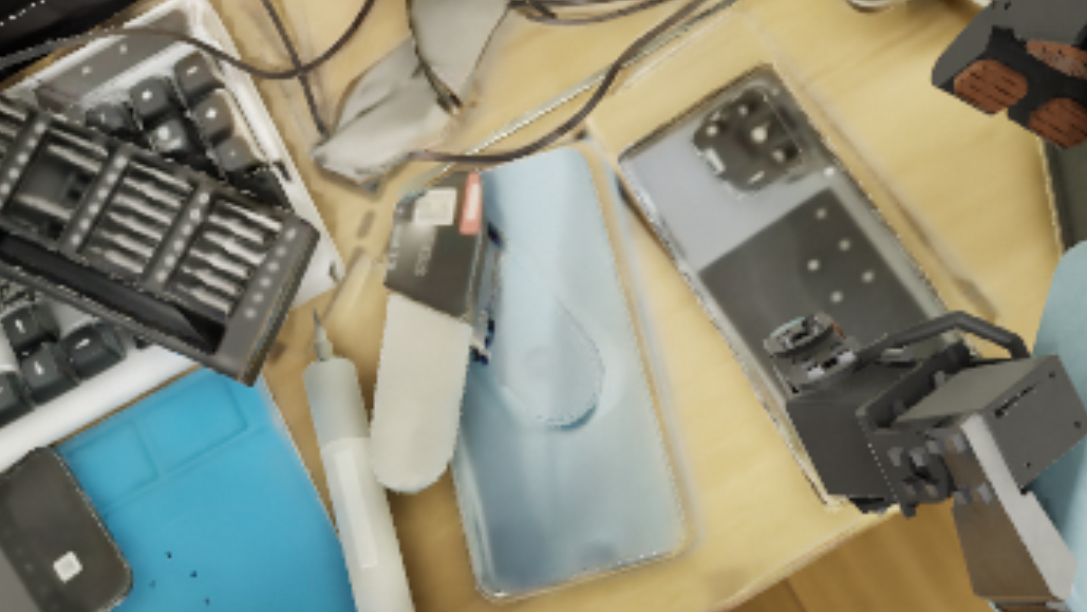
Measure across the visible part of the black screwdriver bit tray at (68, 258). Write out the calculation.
True size ~ 6.3 cm
Edge pixels: (66, 303), (133, 146)
Size in the image = sqrt((133 - 66)**2 + (303 - 146)**2) = 171 px
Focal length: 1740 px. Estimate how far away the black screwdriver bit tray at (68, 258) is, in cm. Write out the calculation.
Distance = focal length * true size / size in the image = 1740 * 6.3 / 171 = 64.1 cm
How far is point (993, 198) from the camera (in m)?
0.638
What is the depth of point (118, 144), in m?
0.643
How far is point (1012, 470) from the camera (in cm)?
33.4
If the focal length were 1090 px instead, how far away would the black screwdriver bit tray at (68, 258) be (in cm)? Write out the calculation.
Distance = focal length * true size / size in the image = 1090 * 6.3 / 171 = 40.2 cm
